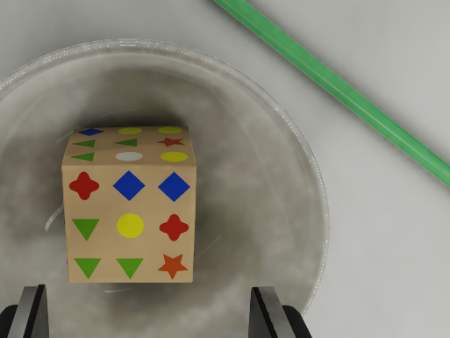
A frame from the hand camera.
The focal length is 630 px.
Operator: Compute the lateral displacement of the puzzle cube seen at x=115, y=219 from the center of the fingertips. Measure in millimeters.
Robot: 14 millimeters left
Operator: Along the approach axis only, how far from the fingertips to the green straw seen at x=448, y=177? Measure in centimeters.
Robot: 10.5 centimeters
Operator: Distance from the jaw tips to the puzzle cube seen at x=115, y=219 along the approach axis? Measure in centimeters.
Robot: 4.8 centimeters
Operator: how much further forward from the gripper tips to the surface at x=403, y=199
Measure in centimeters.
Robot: 11.3 centimeters
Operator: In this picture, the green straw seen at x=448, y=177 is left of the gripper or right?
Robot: Right
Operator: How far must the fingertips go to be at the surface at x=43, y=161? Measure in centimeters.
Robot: 11.2 centimeters
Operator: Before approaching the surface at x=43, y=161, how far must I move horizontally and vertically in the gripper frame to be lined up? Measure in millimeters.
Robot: 49 millimeters left and 22 millimeters up
